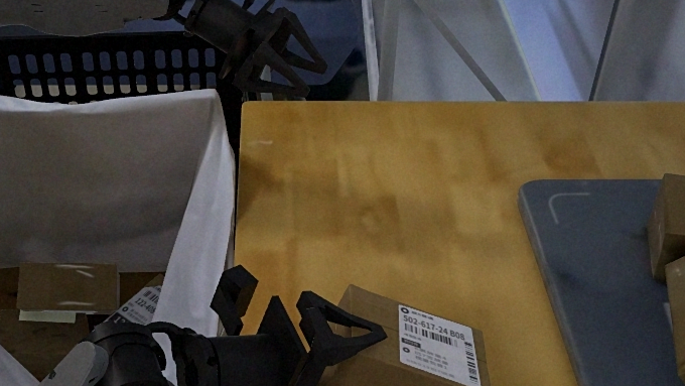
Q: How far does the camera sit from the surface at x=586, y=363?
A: 992 millimetres.
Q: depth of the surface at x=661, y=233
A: 1074 millimetres.
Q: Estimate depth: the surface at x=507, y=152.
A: 1317 millimetres.
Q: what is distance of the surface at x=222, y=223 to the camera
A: 1173 millimetres.
